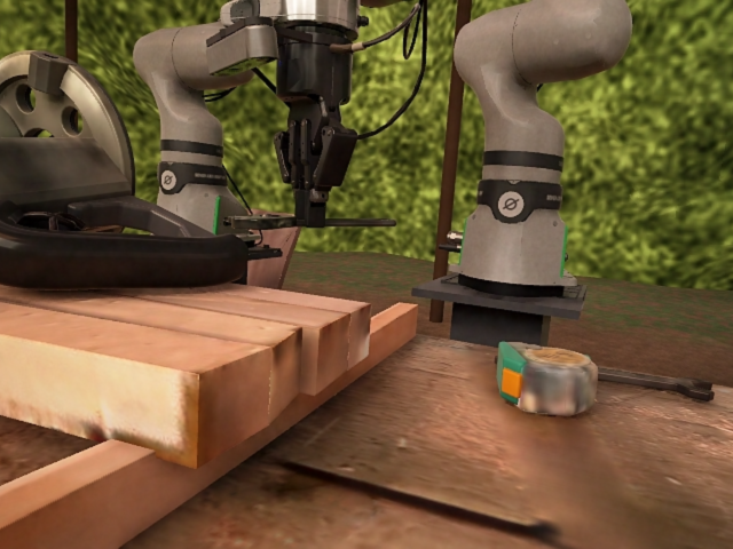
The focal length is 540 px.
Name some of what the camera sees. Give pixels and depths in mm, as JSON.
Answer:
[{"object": "light wood offcut", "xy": [165, 392], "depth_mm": 200}, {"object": "tape measure", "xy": [572, 394], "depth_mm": 341}]

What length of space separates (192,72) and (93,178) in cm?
67.0

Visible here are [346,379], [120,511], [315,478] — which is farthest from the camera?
[346,379]

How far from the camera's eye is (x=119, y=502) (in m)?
0.192

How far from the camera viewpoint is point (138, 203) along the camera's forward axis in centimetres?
38.5

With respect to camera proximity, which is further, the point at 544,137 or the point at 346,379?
the point at 544,137

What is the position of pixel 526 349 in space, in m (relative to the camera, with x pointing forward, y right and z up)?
(0.386, 0.115, -0.054)

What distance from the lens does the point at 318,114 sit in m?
0.518

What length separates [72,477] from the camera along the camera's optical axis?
181 mm

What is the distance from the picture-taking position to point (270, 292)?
0.368 m

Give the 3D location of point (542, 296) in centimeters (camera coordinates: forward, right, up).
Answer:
(75.3, 24.6, -3.1)

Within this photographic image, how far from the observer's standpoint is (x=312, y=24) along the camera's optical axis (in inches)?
19.83

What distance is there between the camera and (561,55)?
2.241 ft

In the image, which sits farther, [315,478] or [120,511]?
[315,478]

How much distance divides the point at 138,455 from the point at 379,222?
1.421 feet

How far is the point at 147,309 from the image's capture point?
29.4 centimetres

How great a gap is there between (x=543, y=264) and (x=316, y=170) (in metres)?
0.375

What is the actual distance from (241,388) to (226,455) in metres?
0.049
